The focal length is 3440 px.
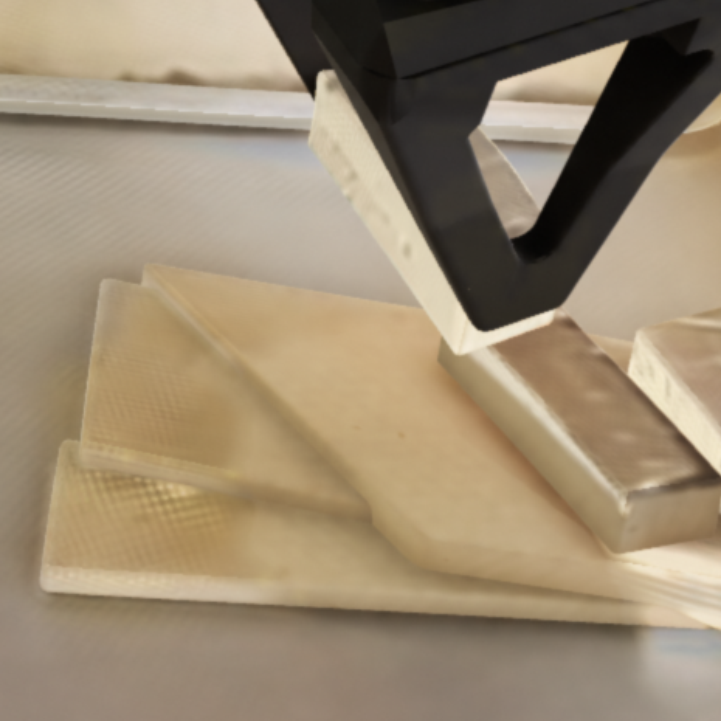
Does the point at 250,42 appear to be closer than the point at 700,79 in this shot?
No

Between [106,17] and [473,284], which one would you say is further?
[106,17]

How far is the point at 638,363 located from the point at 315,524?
58 mm

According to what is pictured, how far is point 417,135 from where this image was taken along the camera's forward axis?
1.438ft

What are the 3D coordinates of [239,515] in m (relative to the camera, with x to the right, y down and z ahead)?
(-0.019, 0.024, 0.528)

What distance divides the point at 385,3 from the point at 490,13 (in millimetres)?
14

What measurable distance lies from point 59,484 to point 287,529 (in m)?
0.036

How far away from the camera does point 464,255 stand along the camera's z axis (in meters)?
0.479

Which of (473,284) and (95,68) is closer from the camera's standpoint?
(473,284)

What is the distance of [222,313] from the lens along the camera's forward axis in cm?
55.1

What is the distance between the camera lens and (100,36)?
0.589 metres

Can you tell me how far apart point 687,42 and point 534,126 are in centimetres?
15.1

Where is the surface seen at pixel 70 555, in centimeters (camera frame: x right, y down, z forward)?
(-4.3, 2.9, 51.6)

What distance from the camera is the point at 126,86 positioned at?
58.7 cm

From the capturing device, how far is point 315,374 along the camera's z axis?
54.2cm

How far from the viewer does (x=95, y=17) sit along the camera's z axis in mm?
585

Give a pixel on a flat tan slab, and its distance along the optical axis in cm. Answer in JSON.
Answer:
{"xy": [238, 473], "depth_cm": 52.9}

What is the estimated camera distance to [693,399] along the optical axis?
52.9 cm
